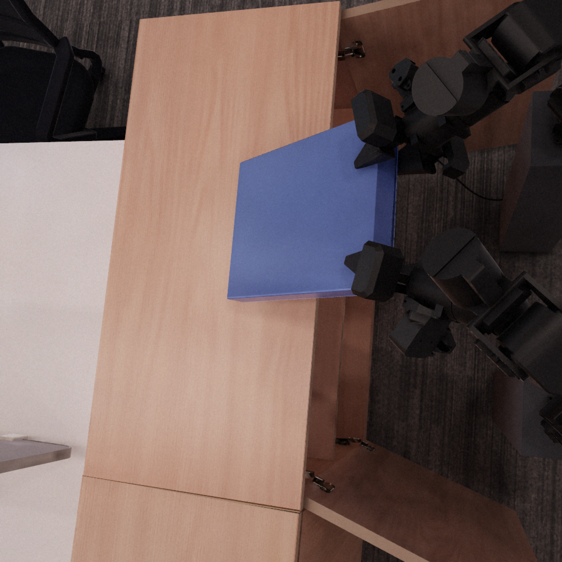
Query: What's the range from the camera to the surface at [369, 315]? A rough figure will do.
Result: In camera coordinates, the surface at [369, 315] has a depth of 179 centimeters.
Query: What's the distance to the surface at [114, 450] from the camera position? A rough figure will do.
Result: The surface at [114, 450] sits 107 centimeters from the camera.
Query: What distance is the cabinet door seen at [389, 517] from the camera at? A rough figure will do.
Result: The distance from the camera to the cabinet door seen at [389, 517] is 106 centimeters.
